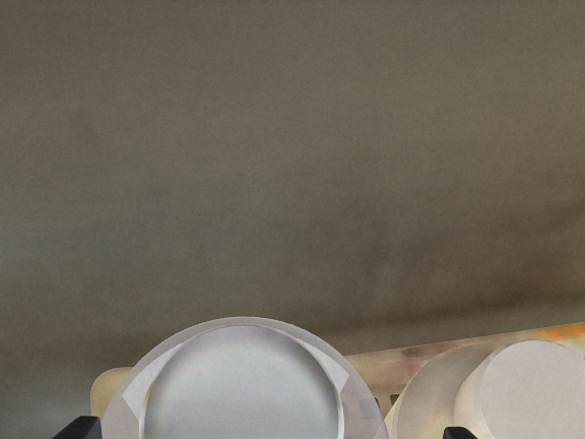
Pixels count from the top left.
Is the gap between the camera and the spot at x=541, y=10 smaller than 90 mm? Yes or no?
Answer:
No
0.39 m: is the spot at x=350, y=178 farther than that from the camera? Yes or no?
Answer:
No
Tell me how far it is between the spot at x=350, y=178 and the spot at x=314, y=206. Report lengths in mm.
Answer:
17 mm
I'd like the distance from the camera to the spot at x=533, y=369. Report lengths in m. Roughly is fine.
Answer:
0.18 m
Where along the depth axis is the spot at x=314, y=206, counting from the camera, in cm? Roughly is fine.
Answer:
22 cm
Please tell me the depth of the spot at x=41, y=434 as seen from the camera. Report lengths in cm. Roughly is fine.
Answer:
41 cm
